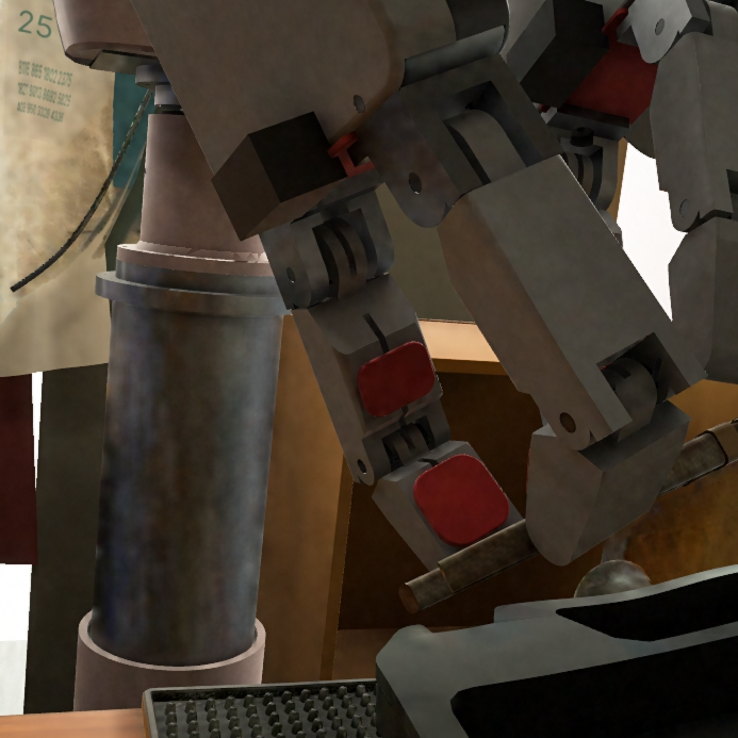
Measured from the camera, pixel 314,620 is 128.9 cm away.
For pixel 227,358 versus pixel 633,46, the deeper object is pixel 227,358.
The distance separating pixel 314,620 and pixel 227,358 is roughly 59.1 cm.
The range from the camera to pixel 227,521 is 81.9 cm.
